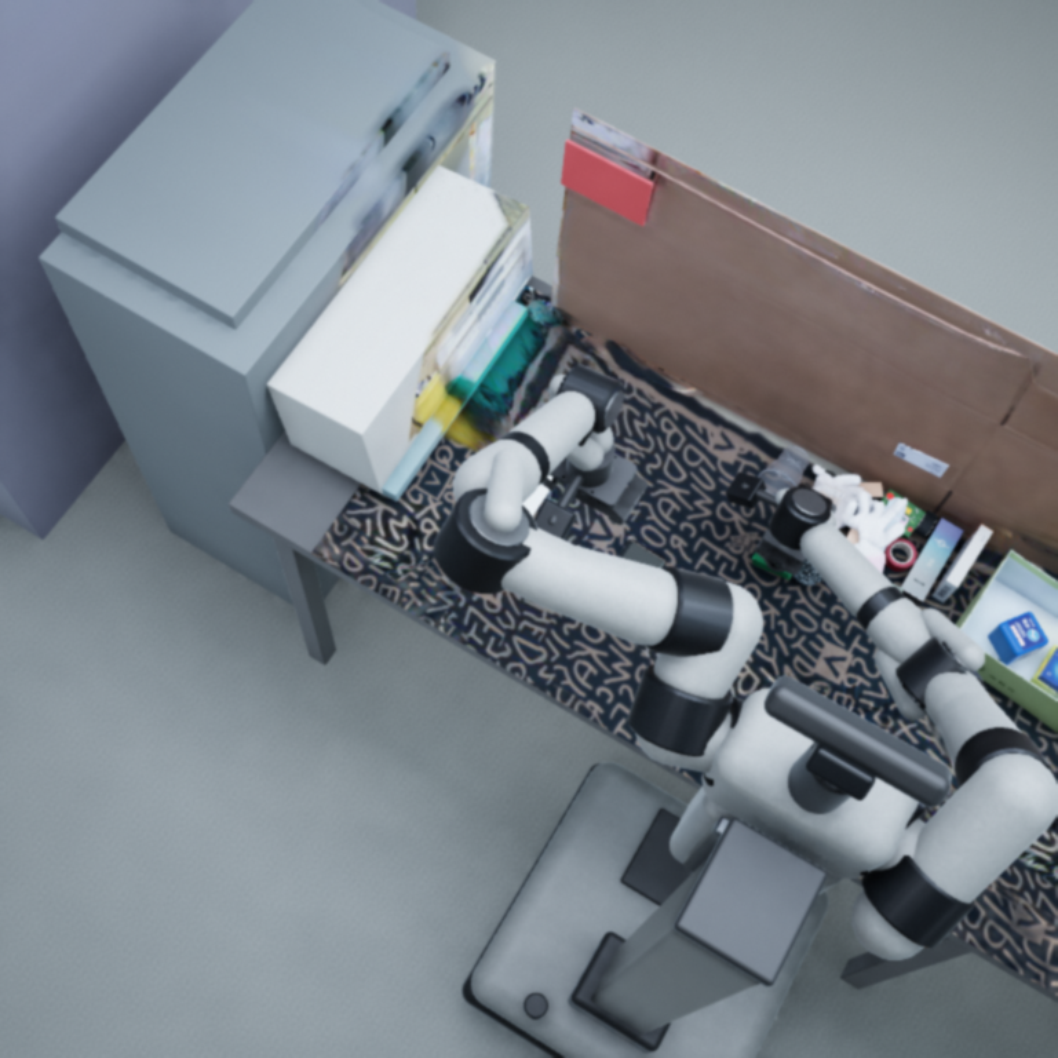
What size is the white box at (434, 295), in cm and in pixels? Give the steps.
True size ≈ 48.2 cm
Edge pixels: (319, 460), (505, 195)
Size in pixels = √((505 - 319)² + (460 - 195)²) = 324 px
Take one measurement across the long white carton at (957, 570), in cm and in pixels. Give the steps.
True size ≈ 12.6 cm
Edge pixels: (939, 600), (986, 526)
Size in pixels = √((986 - 939)² + (600 - 526)²) = 88 px
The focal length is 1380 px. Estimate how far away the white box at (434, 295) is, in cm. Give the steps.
Depth = focal length × true size / size in pixels = 1380 × 48.2 / 324 = 205.3 cm
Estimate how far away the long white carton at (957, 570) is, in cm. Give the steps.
Depth = focal length × true size / size in pixels = 1380 × 12.6 / 88 = 197.6 cm
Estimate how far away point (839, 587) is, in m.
1.690
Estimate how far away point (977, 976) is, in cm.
253.7
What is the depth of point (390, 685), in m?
2.699
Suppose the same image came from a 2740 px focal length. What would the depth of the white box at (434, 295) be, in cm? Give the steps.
Depth = focal length × true size / size in pixels = 2740 × 48.2 / 324 = 407.6 cm
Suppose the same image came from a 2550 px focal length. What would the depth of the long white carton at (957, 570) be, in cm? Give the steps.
Depth = focal length × true size / size in pixels = 2550 × 12.6 / 88 = 365.1 cm
